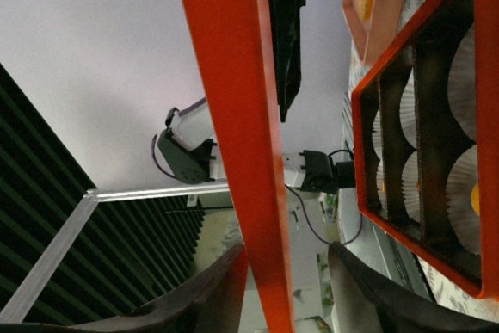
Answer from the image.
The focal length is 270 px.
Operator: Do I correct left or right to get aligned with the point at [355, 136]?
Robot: Right.
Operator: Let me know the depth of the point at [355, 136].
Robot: 18.2 inches.
